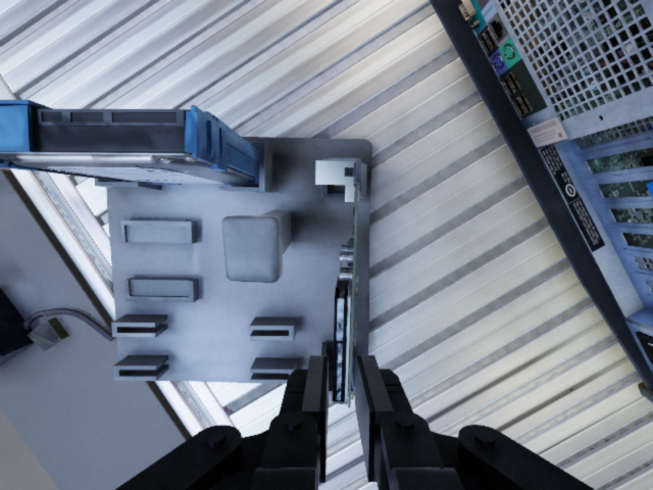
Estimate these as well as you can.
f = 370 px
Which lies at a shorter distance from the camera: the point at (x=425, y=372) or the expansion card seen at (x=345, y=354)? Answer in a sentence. The nearer to the camera, of the point at (x=425, y=372) and the expansion card seen at (x=345, y=354), is the expansion card seen at (x=345, y=354).
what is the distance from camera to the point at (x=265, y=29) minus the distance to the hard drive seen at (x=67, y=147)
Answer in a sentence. The point at (x=265, y=29) is more remote from the camera than the hard drive seen at (x=67, y=147) by 15cm.
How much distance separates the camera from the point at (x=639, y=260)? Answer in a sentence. The point at (x=639, y=260) appears at a camera distance of 28cm.
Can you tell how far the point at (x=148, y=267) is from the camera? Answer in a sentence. As far as I can tell, the point at (x=148, y=267) is 32cm from the camera.
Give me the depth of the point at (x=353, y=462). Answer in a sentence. The z-distance from the camera to the point at (x=353, y=462) is 34cm.
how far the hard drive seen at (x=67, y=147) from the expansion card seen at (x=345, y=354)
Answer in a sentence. From the hard drive seen at (x=67, y=147) to the expansion card seen at (x=345, y=354) it is 18cm.
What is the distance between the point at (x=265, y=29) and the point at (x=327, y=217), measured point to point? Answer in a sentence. The actual distance between the point at (x=265, y=29) and the point at (x=327, y=217) is close to 16cm.
